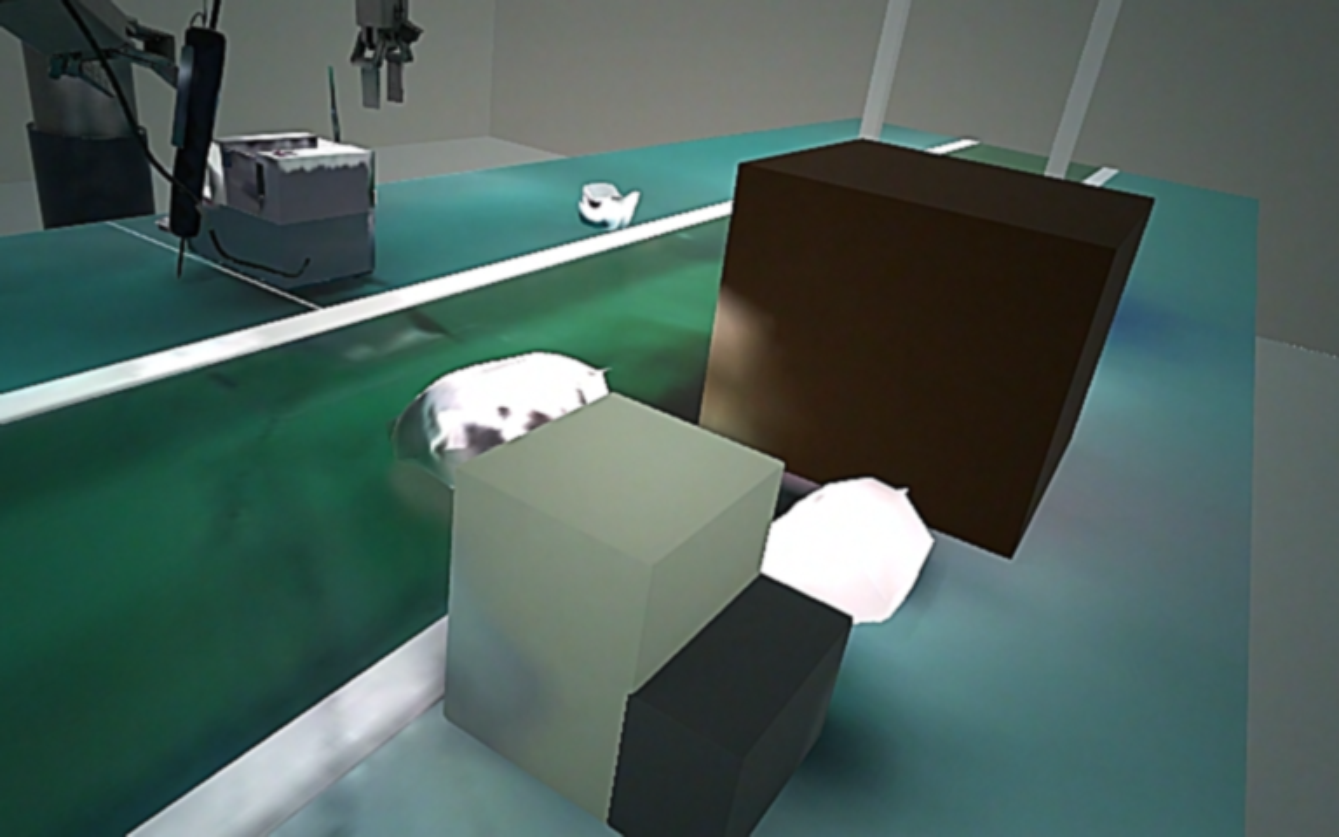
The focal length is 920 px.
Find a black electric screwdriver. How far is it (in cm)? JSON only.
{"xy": [203, 115], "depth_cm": 99.3}
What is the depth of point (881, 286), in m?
0.727
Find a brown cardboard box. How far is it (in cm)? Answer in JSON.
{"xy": [917, 367], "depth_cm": 73.2}
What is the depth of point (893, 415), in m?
0.756
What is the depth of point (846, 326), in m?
0.753
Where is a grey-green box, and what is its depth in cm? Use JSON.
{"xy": [647, 567], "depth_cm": 39.2}
